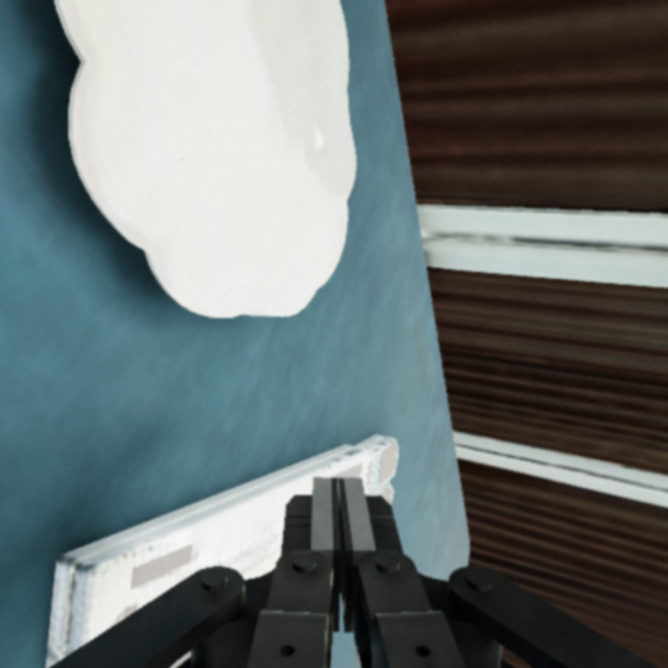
the point at <215, 57> alignment move from the gripper axis (cm; positive means right and down):
[-3.7, -12.3]
the point at <651, 154> lateral position vs fingertips (cm; use signs: + is right):
+20.4
Euclidean distance to the point at <643, 310> from fingertips (cm):
40.5
TCP to the point at <215, 57> along tool axis (cm):
6.9
fingers to the point at <651, 154> forward along the gripper's pointing direction (cm):
26.5
Tool tip up/down in camera frame to the point at <651, 154>:
up
